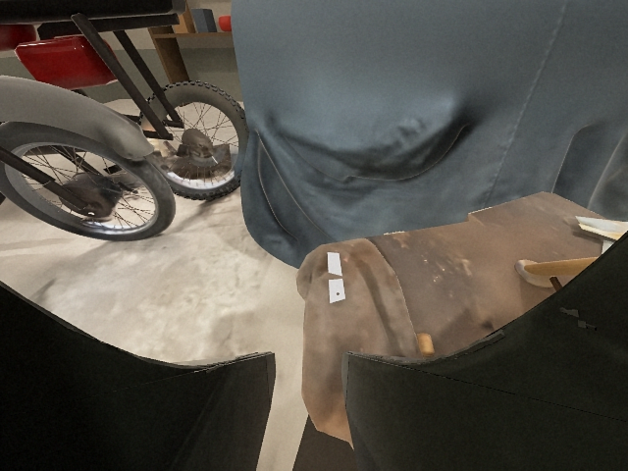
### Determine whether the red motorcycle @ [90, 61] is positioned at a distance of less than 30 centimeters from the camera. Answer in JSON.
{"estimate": false}

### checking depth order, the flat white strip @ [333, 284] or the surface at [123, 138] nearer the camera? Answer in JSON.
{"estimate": "flat white strip @ [333, 284]"}

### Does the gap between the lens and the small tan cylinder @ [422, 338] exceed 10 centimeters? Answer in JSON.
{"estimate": true}

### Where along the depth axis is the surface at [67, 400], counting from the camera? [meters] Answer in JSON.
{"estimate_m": 0.016}

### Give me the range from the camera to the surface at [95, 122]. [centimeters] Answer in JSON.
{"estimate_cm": 60.0}

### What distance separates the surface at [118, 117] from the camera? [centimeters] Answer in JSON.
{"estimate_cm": 61.7}

